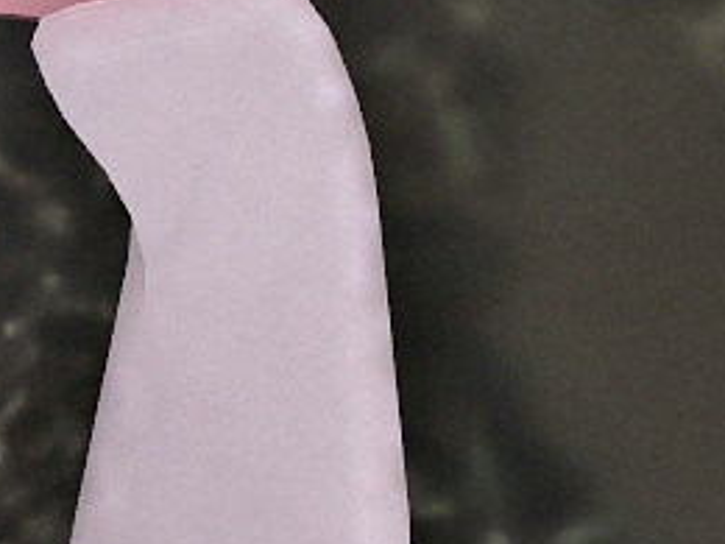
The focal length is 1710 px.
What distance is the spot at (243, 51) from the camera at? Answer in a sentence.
Seen from the camera, the spot at (243, 51) lies at a depth of 172 millimeters.
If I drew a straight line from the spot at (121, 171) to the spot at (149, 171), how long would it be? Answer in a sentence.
A straight line from the spot at (121, 171) to the spot at (149, 171) would be 3 millimeters long.
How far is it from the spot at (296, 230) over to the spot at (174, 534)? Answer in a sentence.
Measured in 3D, the distance from the spot at (296, 230) to the spot at (174, 534) is 32 millimeters.
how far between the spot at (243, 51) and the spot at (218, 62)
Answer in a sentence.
The distance of the spot at (243, 51) from the spot at (218, 62) is about 3 millimeters.
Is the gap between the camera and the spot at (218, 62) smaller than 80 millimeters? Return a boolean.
False
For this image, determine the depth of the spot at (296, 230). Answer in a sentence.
The distance from the camera to the spot at (296, 230) is 170 millimeters.
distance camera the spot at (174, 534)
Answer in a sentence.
The distance between the lens and the spot at (174, 534) is 166 millimeters.
